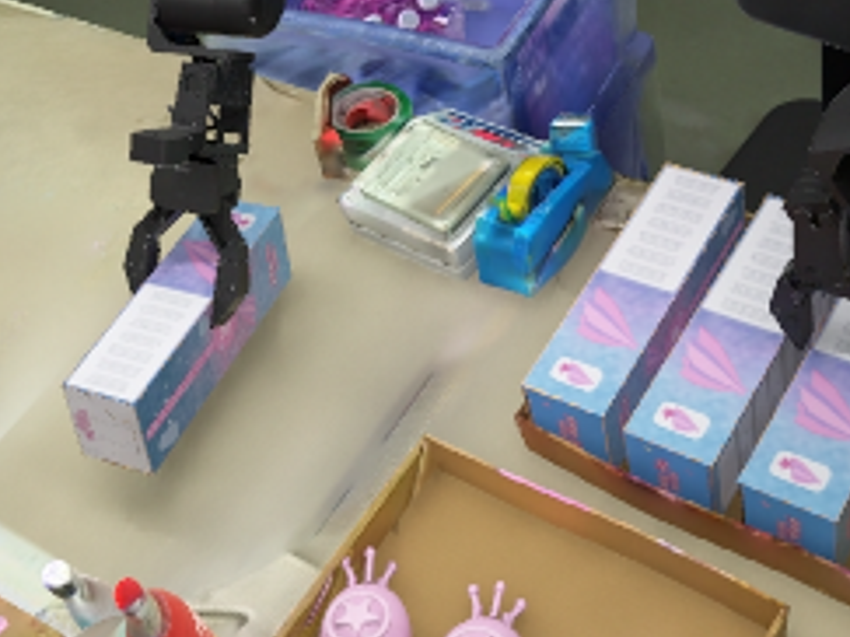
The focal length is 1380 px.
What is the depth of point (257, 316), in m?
1.54
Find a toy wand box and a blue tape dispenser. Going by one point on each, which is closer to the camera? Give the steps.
Toy wand box: at (113, 386), depth ~ 135.1 cm
Blue tape dispenser: at (547, 190), depth ~ 151.2 cm
Comparison: 135.1 < 151.2
Closer to the camera: toy wand box
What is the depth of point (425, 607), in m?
1.29
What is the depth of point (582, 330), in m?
1.34
